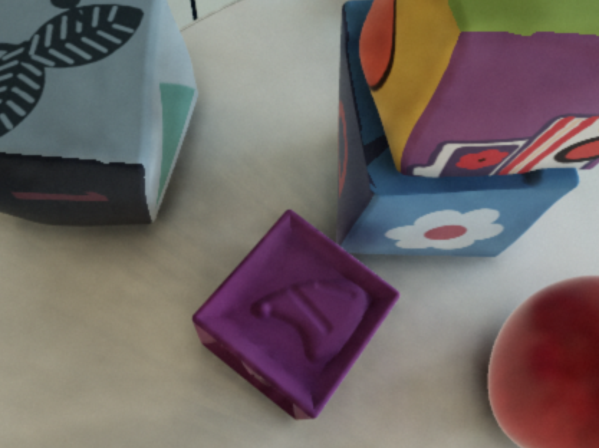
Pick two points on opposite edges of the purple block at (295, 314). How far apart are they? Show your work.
Real span ≈ 5.3 cm
Edges: (234, 268), (355, 361)
Span in pixels = √((355 - 234)² + (361 - 268)²) = 153 px
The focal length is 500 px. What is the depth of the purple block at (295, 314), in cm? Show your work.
Depth = focal length · real span / span in pixels = 500 · 5.3 / 153 = 17.3 cm
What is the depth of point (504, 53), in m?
0.107
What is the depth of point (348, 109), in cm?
18.8
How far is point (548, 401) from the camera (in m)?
0.177
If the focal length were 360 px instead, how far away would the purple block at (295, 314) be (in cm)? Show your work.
Depth = focal length · real span / span in pixels = 360 · 5.3 / 153 = 12.5 cm
